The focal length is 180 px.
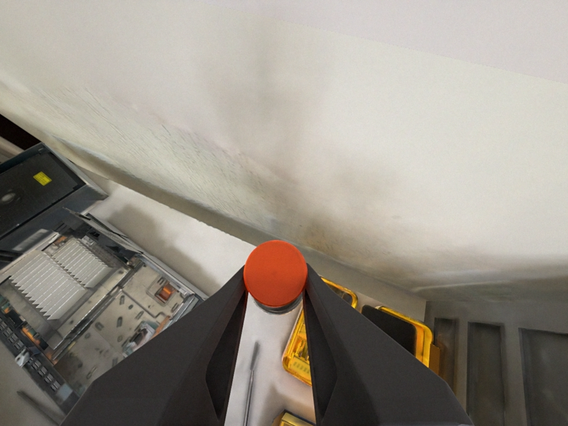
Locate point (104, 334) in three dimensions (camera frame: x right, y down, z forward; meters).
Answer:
(-0.248, 0.168, 0.242)

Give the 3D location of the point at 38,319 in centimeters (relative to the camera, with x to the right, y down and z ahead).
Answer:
(-33.8, 14.7, 24.1)

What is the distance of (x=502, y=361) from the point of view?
184 mm

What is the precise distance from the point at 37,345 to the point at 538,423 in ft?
1.83

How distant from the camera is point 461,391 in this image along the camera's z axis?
207mm

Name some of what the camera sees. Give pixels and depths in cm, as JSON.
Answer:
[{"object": "orange cylinder", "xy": [286, 266], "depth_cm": 9.2}]

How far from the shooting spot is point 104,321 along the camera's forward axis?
0.25 meters

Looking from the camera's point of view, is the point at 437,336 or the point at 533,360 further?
the point at 437,336

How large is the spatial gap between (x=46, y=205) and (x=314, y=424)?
0.57 m

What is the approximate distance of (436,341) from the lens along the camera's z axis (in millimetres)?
267

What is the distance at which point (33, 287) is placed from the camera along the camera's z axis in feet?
0.82

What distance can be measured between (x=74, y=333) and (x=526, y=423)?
0.51 meters

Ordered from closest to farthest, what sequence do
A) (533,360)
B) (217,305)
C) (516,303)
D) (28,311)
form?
(217,305)
(533,360)
(516,303)
(28,311)

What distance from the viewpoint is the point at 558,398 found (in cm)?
14.6

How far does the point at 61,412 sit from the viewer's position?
0.21 meters

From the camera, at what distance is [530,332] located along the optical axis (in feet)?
0.59

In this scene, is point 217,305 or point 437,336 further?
point 437,336

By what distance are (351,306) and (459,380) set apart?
0.29m
